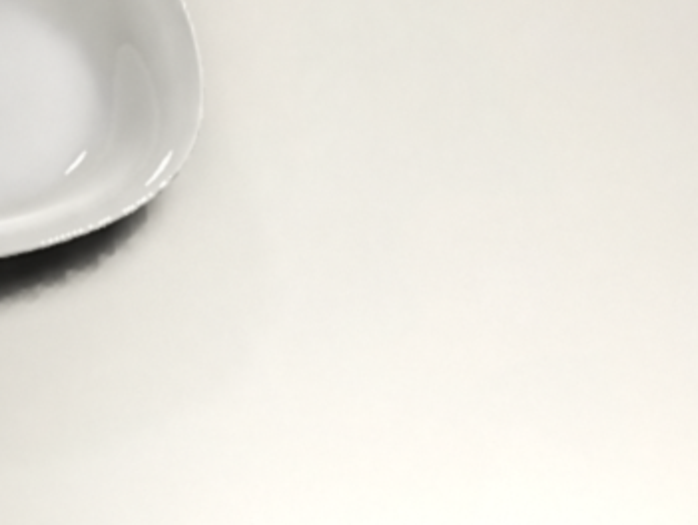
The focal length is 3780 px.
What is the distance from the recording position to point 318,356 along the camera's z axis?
1.702 meters

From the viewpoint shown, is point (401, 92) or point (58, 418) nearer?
point (58, 418)

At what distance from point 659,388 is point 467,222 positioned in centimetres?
11.9

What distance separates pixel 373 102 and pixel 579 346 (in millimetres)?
157

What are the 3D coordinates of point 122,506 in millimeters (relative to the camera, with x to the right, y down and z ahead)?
(-99, 106, 1650)

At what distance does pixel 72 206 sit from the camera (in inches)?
66.62

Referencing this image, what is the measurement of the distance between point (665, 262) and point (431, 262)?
10.9cm

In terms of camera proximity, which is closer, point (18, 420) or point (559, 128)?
point (18, 420)

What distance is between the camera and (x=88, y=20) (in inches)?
69.65

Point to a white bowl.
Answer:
(10, 122)

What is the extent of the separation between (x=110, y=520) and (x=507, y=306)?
0.215 metres

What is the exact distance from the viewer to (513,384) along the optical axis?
1707 mm

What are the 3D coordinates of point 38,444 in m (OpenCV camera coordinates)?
(-0.136, 0.080, 1.661)

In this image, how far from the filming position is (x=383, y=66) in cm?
179.3

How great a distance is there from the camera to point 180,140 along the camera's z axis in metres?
1.707

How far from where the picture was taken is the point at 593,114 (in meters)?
1.792

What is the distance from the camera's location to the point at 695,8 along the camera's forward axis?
72.17 inches
